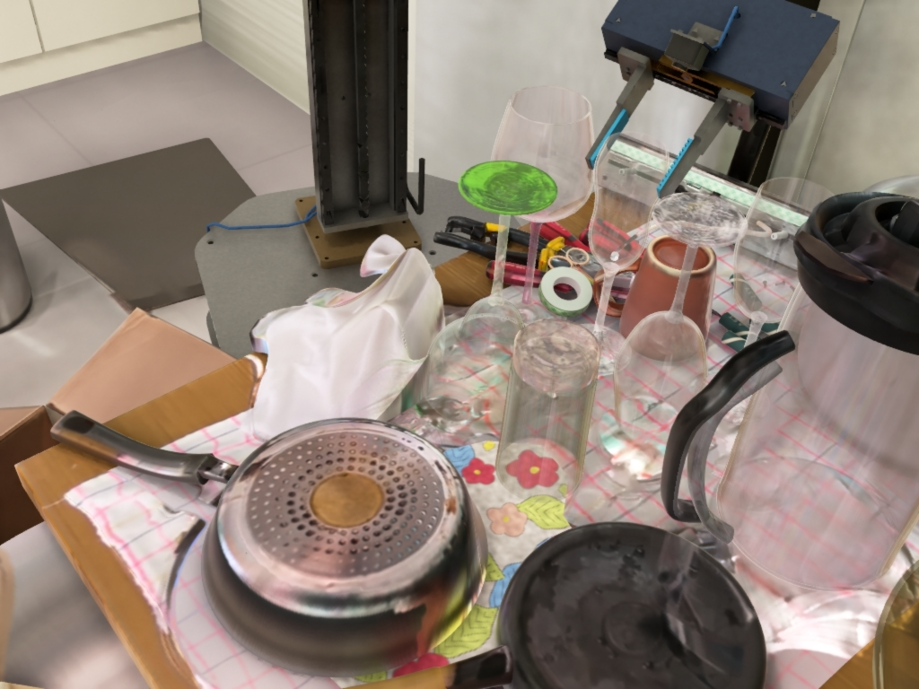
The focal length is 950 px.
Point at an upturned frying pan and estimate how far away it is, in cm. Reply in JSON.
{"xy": [390, 538], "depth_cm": 63.4}
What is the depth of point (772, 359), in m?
0.597
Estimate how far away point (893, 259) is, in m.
0.533
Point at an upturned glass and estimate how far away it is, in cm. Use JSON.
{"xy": [480, 389], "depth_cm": 76.7}
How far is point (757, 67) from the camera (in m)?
0.695
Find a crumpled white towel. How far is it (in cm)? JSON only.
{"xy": [317, 336], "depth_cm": 82.7}
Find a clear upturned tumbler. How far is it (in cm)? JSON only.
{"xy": [529, 424], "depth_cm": 68.3}
